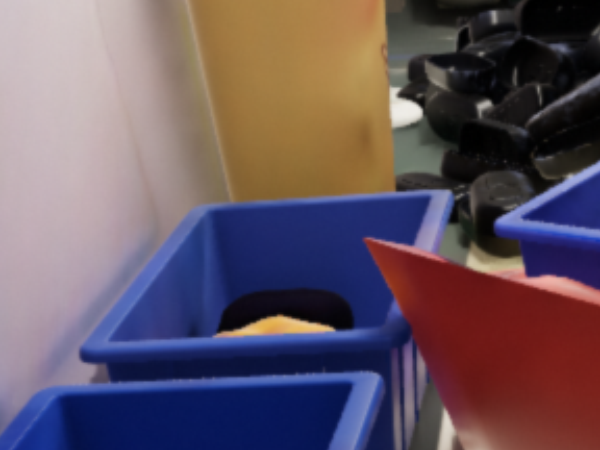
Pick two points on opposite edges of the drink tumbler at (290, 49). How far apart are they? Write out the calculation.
Real size ~ 7.3 cm
Opposite edges: (200, 62), (385, 37)
Size in pixels = sqrt((385 - 200)**2 + (62 - 37)**2) = 187 px
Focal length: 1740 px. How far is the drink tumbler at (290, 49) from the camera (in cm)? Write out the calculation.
Distance = focal length * real size / size in pixels = 1740 * 7.3 / 187 = 67.9 cm
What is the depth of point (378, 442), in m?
0.51
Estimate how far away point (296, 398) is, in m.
0.47
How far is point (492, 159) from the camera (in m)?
0.81
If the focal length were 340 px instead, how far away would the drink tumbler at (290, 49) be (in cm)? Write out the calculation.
Distance = focal length * real size / size in pixels = 340 * 7.3 / 187 = 13.3 cm
